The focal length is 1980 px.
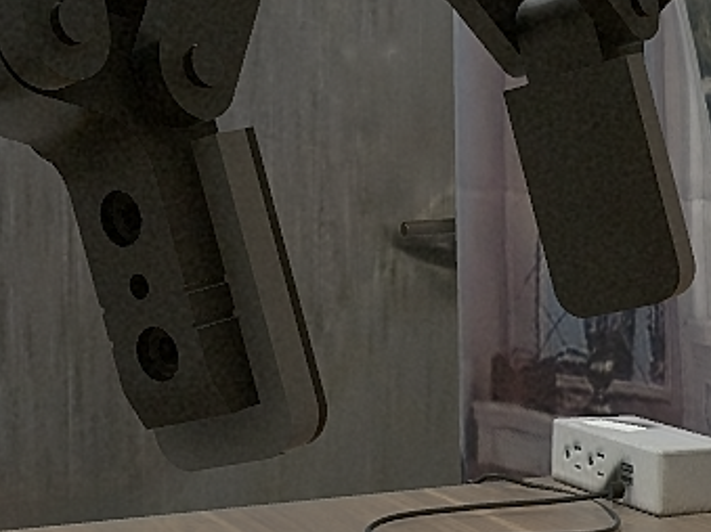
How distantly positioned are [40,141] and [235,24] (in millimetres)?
26

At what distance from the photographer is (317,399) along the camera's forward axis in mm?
228

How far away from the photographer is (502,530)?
4.203ft

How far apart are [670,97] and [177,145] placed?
1.214 metres

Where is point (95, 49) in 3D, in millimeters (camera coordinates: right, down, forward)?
(-27, -23, 210)

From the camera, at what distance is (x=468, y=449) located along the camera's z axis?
5.336 ft

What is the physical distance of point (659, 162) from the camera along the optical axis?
11.75 inches

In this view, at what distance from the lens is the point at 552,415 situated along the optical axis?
60.39 inches

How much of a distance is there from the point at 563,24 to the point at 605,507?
3.514ft

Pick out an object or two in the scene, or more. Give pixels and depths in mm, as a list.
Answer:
- white power box [653,455]: 1320 mm

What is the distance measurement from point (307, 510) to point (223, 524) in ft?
0.228

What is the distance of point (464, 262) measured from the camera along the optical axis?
1.621 meters

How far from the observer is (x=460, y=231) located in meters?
1.625

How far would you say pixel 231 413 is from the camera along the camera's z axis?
223 mm

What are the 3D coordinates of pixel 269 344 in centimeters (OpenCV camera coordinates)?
(-1.0, 0.9, 22.4)
